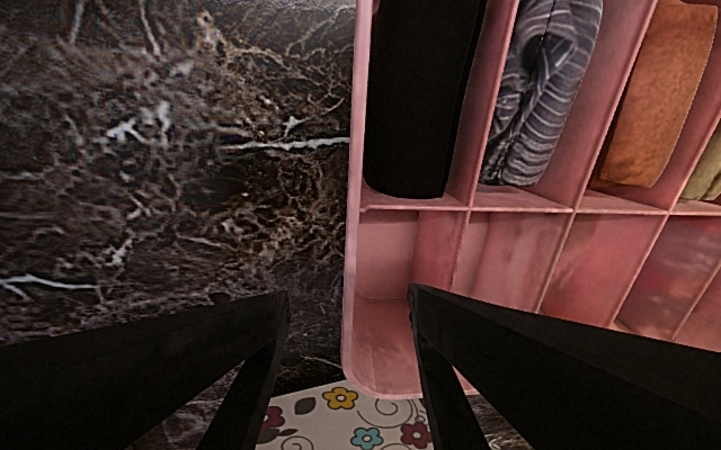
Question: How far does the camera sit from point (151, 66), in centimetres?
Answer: 15.2 centimetres

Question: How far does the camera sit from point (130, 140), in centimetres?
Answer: 16.5 centimetres

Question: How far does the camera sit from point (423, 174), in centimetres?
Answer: 13.4 centimetres

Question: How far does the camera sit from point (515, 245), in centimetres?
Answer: 18.3 centimetres

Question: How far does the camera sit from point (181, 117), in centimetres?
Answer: 16.4 centimetres

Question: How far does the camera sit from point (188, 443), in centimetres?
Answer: 27.8 centimetres

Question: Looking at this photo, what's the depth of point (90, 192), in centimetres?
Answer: 17.5 centimetres

